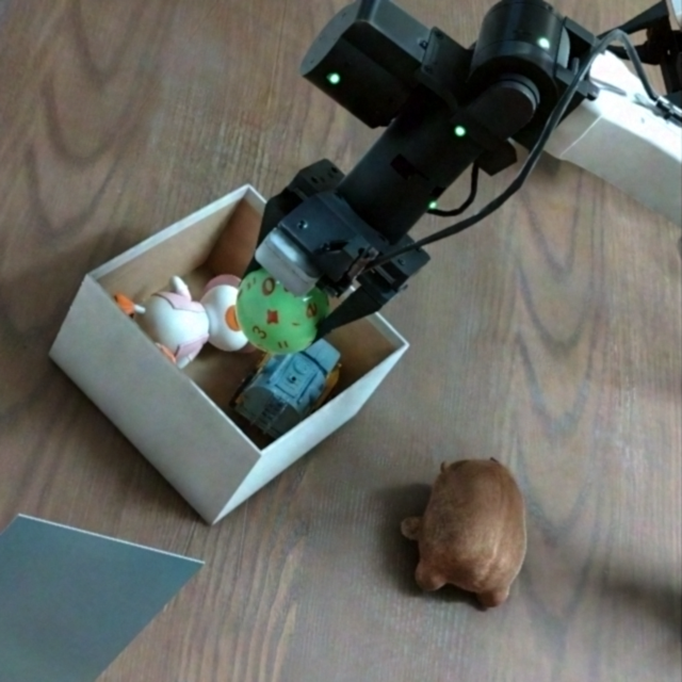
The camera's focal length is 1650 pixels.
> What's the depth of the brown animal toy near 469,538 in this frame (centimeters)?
about 123 cm
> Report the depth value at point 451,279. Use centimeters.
about 149 cm
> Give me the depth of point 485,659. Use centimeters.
about 125 cm
